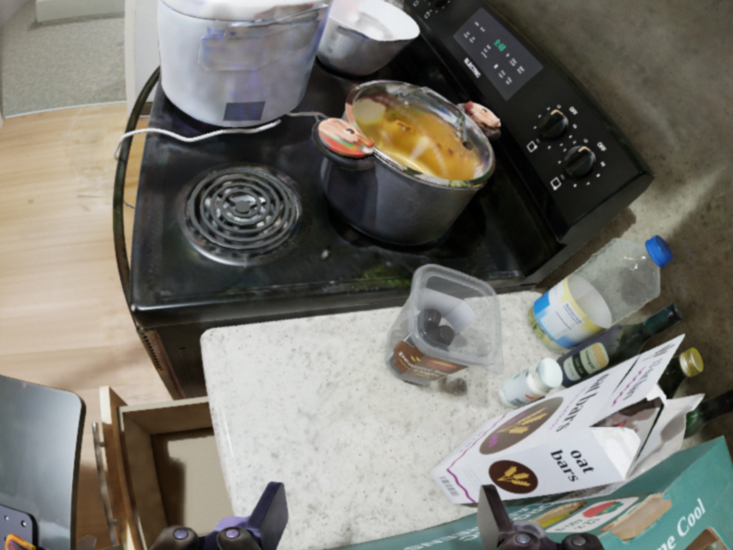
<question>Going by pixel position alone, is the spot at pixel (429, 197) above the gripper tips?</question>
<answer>Yes.</answer>
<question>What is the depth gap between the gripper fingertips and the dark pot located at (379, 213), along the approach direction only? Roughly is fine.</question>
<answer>0.33 m.</answer>
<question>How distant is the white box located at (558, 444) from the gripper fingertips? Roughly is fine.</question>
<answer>0.18 m.</answer>
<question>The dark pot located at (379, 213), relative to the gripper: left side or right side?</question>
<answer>Left.</answer>
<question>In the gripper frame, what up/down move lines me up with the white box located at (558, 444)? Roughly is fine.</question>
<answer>Down: 0.04 m.</answer>
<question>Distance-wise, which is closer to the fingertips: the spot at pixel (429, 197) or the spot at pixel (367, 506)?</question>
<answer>The spot at pixel (367, 506).</answer>
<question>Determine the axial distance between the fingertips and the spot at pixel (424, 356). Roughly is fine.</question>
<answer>0.25 m.</answer>
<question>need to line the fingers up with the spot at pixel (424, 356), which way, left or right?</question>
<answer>Right.</answer>
